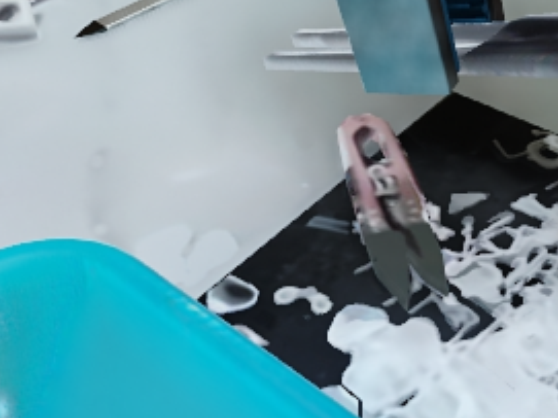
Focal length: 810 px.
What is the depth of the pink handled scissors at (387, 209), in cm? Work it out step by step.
True size ≈ 2.7 cm
Edges: (357, 220), (423, 198)
Size in the image = √((423 − 357)² + (220 − 198)²) = 70 px
Depth = focal length × true size / size in the image = 810 × 2.7 / 70 = 31.2 cm
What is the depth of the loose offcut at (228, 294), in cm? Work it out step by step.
True size ≈ 1.8 cm
Edges: (207, 294), (259, 294)
Size in the image = 259 − 207 = 52 px
Depth = focal length × true size / size in the image = 810 × 1.8 / 52 = 28.0 cm
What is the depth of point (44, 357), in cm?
22.2
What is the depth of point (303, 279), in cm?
28.7
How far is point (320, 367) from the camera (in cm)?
25.7
